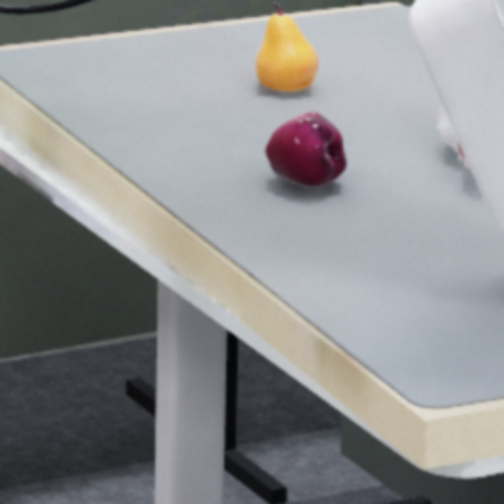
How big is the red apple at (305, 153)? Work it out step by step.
Physical span ≈ 8.3 cm
Edges: (273, 170), (341, 136)
Span in the image = sqrt((341 - 273)^2 + (170 - 136)^2) = 76 px
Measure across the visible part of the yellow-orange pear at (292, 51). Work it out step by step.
Physical span ≈ 6.8 cm
Edges: (262, 41), (317, 60)
Span in the image = sqrt((317 - 262)^2 + (60 - 41)^2) = 58 px
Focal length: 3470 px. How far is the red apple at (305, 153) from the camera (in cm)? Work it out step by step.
Distance from the camera = focal length * physical span / span in the image = 3470 * 8.3 / 76 = 379.0 cm
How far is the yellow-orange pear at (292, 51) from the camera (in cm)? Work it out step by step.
Distance from the camera = focal length * physical span / span in the image = 3470 * 6.8 / 58 = 406.8 cm
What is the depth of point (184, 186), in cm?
370.8
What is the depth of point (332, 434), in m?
5.08
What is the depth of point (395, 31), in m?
4.29
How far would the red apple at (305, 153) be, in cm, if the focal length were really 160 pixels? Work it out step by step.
Distance from the camera = focal length * physical span / span in the image = 160 * 8.3 / 76 = 17.5 cm
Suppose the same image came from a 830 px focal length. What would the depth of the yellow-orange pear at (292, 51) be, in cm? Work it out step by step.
Distance from the camera = focal length * physical span / span in the image = 830 * 6.8 / 58 = 97.3 cm
